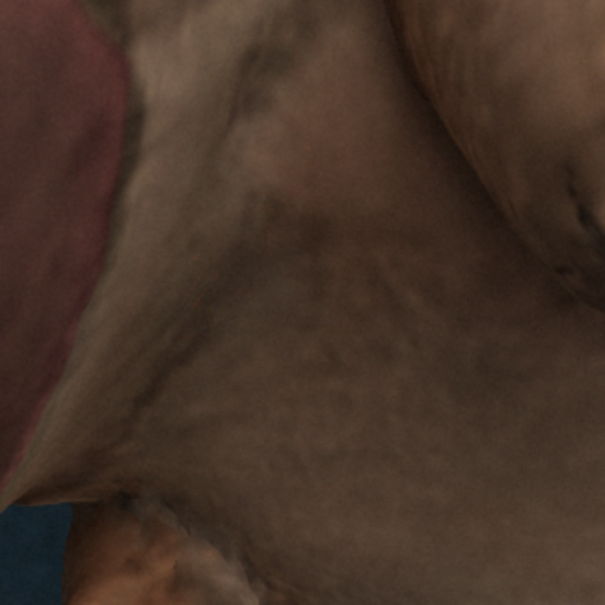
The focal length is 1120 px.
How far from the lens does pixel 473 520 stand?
95mm

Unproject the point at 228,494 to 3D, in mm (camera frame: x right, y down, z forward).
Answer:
(-7, 19, 108)

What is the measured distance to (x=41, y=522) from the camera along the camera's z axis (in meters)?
0.233

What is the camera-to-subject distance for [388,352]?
0.310 feet

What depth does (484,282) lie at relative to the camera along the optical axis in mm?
87

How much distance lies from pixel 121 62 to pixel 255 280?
3.0 cm

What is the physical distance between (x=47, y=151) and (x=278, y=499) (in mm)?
47

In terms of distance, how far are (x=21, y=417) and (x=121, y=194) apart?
0.019 meters

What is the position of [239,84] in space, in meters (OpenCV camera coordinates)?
(-0.005, -0.016, 0.086)

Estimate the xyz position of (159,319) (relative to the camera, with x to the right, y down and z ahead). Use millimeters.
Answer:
(-12, 1, 93)

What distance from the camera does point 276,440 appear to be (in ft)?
0.336

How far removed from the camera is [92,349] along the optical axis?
86 millimetres

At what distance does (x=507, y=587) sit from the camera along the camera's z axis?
0.318 ft

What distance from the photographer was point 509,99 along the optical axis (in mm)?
62

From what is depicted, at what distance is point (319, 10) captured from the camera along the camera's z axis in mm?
88
